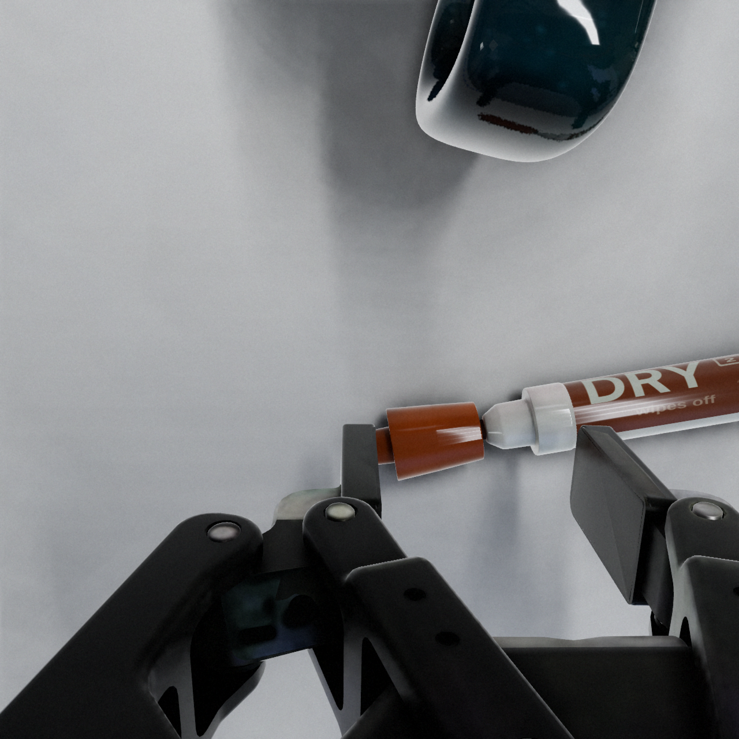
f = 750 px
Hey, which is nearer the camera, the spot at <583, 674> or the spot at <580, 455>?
The spot at <583, 674>
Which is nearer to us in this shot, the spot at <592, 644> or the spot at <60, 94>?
The spot at <592, 644>
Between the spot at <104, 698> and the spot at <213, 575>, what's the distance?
2.6 cm
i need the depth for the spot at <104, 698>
8.1 cm
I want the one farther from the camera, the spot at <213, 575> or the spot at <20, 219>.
The spot at <20, 219>
